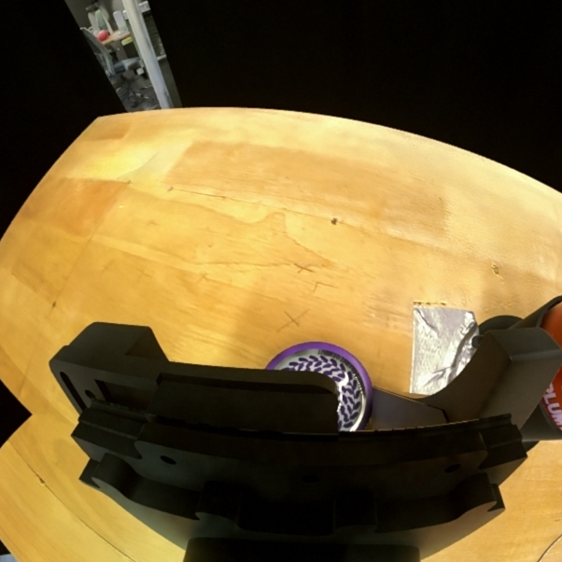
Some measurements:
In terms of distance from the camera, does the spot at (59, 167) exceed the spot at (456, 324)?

Yes

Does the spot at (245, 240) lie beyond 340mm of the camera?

No

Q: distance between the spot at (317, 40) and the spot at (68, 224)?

~500mm

